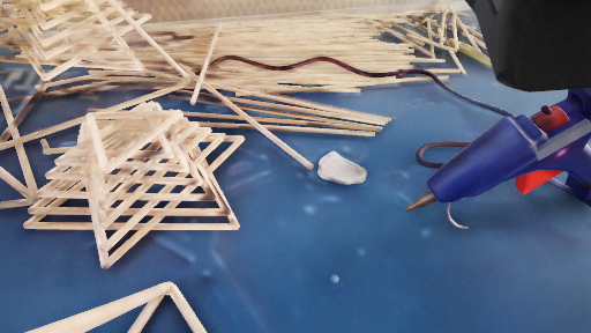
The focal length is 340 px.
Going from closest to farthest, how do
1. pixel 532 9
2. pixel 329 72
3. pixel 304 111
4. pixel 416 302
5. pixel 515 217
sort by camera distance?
pixel 532 9
pixel 416 302
pixel 515 217
pixel 304 111
pixel 329 72

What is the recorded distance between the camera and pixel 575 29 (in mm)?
71

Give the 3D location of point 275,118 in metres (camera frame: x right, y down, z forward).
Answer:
(-0.018, -0.043, 0.306)

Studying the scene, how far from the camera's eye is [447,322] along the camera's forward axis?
0.18 metres

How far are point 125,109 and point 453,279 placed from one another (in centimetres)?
29.8

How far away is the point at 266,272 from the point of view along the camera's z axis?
198 millimetres

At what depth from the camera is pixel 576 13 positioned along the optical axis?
7.0cm

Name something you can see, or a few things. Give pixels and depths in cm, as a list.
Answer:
- stick ornament (65, 5): 27.1 cm
- short loose sticks (421, 39): 40.6 cm
- hot glue gun (502, 152): 18.5 cm
- long stick (261, 127): 28.4 cm
- glue gun cord (303, 63): 35.1 cm

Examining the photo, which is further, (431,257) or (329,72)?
(329,72)

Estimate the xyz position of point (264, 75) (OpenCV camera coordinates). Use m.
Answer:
(-0.031, -0.093, 0.351)

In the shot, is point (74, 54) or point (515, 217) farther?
point (74, 54)

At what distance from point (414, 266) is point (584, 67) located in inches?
5.91

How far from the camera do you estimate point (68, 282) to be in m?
0.19

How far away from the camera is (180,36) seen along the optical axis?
415 millimetres

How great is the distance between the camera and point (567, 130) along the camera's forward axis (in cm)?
18.1

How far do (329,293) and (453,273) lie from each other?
73mm

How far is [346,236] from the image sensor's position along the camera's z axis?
216 millimetres

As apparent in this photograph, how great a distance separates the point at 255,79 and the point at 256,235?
0.18 metres
